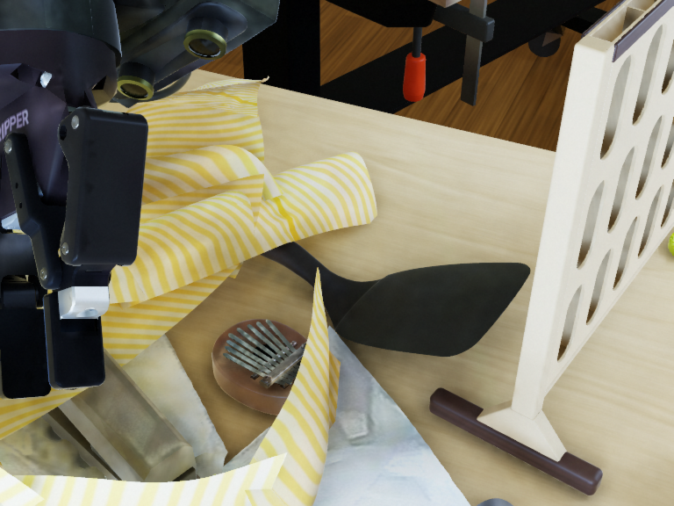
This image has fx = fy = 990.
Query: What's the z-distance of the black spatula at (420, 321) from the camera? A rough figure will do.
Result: 56 cm
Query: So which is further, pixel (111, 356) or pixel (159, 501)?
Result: Pixel (111, 356)
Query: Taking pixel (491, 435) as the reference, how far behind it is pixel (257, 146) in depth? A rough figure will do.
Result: 11 cm
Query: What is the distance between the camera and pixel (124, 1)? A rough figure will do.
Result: 44 cm
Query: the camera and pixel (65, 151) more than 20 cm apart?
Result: Yep
